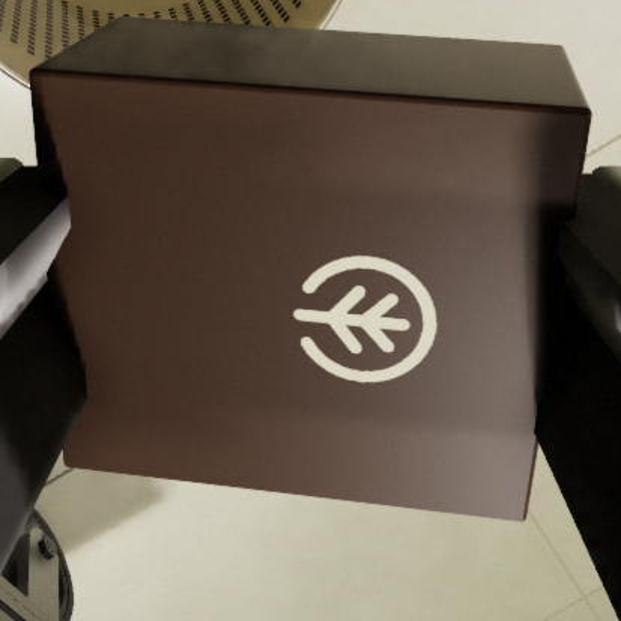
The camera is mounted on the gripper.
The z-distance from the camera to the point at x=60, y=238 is 84 millimetres.
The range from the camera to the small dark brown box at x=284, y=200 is 83 millimetres.
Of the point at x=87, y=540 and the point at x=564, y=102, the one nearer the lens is the point at x=564, y=102.
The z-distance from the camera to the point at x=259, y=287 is 87 millimetres.
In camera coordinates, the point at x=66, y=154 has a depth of 84 millimetres.
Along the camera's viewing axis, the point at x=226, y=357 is 91 millimetres out.
